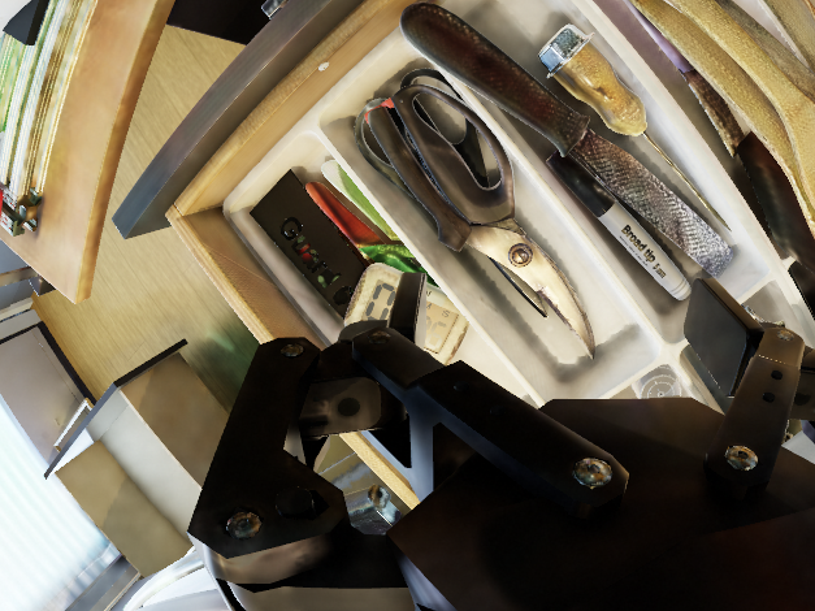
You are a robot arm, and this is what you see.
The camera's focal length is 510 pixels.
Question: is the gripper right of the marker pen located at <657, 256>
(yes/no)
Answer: No

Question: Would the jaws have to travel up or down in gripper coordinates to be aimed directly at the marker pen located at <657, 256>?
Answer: down

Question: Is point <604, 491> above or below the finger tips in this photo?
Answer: Below

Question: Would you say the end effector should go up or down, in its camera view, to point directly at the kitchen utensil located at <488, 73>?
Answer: up

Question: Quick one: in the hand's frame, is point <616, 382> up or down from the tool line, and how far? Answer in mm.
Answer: down by 132

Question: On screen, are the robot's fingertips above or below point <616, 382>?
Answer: Above

